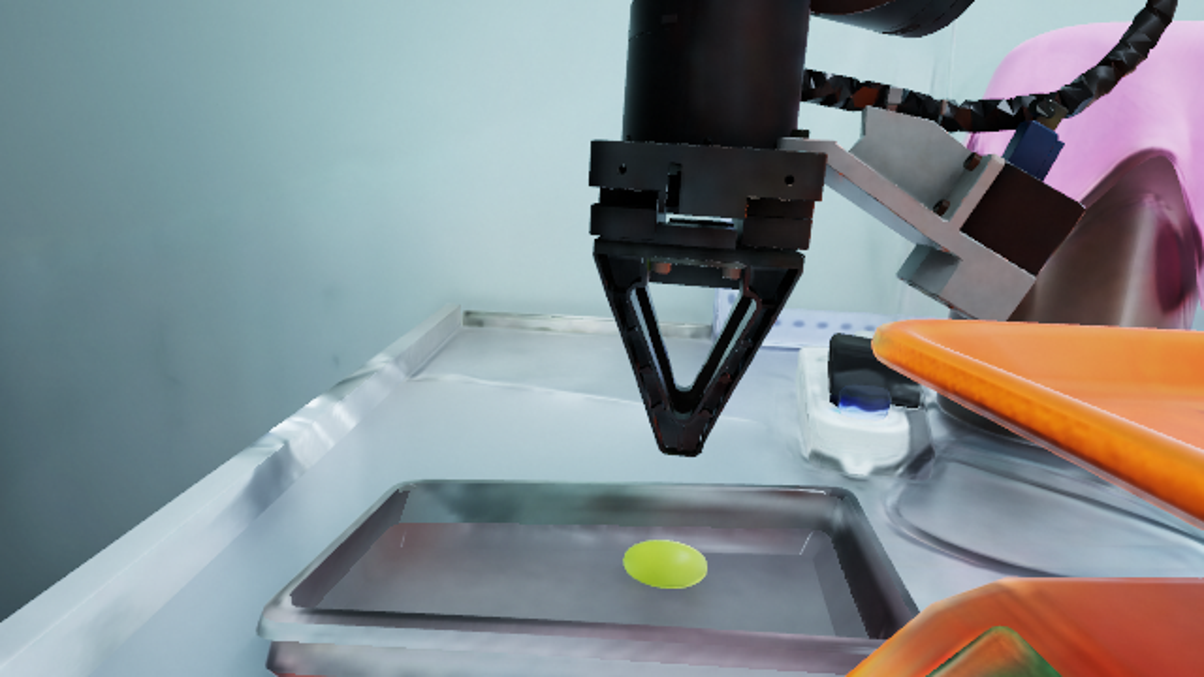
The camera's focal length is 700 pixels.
> Give me a length estimate for the loose grape. In millimetres, please. Format: JSON
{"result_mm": 31}
> Judging by the image, how wide do you think the loose grape is (millimetres)? Format: JSON
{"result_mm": 17}
> Camera distance of the orange scale pan (millimetres)? Format: JSON
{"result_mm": 144}
> What distance separates the loose grape at column 678, row 563 from the orange scale pan at column 1063, row 373 (millimetres)? Format: JSON
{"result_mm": 152}
